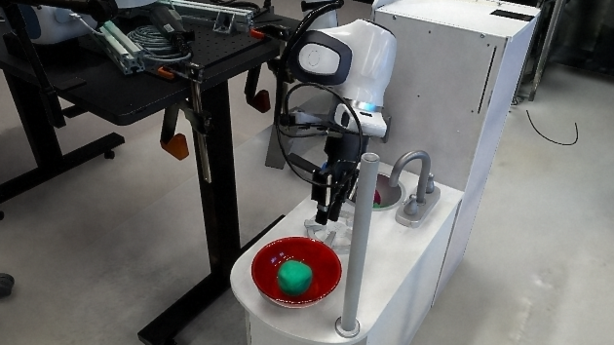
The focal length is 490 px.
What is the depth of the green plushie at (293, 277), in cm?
84.4
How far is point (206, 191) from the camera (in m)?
1.22
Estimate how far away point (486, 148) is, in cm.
123.0
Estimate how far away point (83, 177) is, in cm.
191.4
